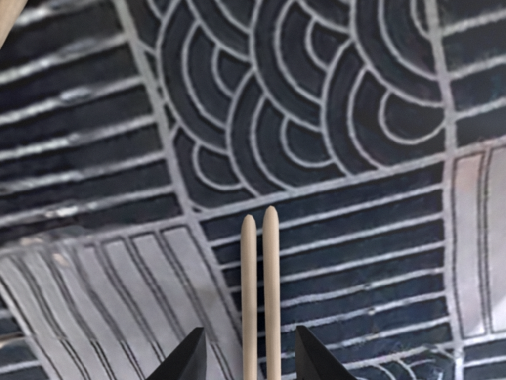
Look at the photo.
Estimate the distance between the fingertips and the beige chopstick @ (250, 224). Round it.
around 4 centimetres

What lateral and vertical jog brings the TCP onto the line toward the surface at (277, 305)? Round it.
right 1 centimetre; up 1 centimetre

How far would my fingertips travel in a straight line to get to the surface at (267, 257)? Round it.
around 3 centimetres

